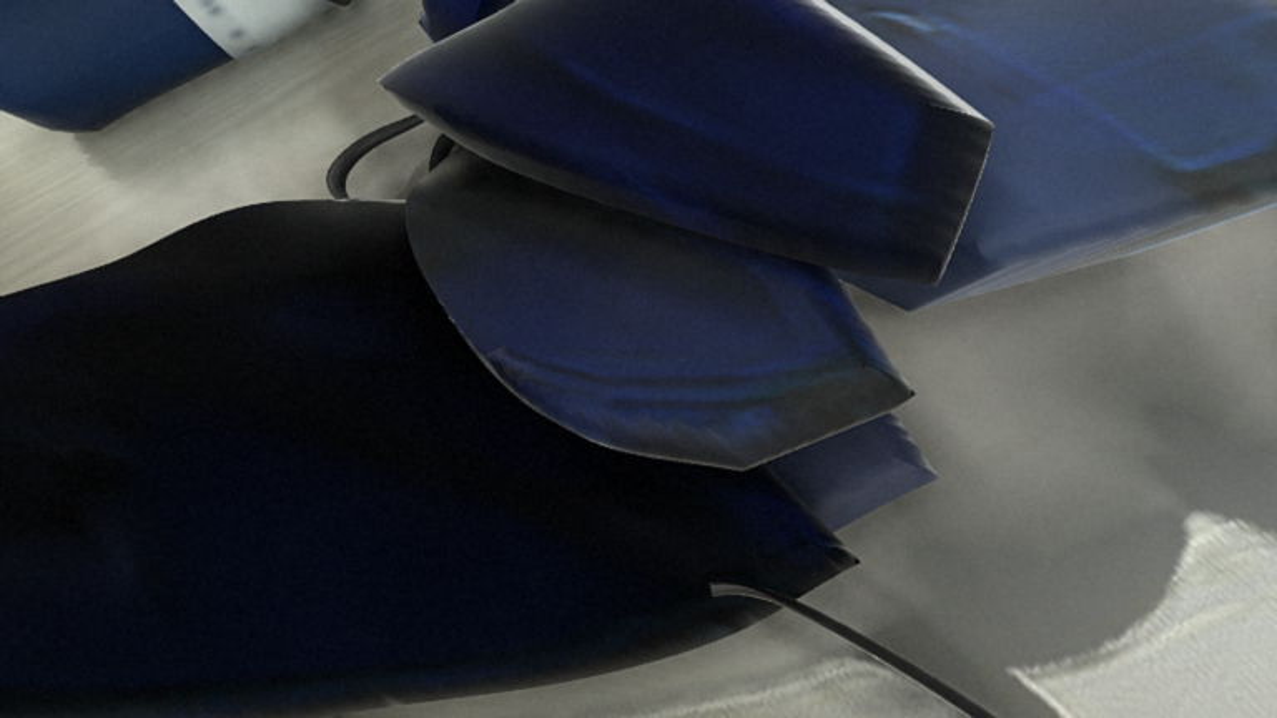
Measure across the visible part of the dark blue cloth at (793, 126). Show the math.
Real size ≈ 9.3 cm
Opposite edges: (460, 31), (979, 179)
Size in the image = sqrt((979 - 460)^2 + (179 - 31)^2) = 540 px
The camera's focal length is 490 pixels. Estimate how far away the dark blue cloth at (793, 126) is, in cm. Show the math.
Distance = focal length * real size / size in the image = 490 * 9.3 / 540 = 8.4 cm
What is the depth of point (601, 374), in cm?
7.6
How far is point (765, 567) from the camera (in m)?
0.086
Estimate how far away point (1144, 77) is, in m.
0.085
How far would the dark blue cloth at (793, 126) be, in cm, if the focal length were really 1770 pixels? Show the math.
Distance = focal length * real size / size in the image = 1770 * 9.3 / 540 = 30.5 cm
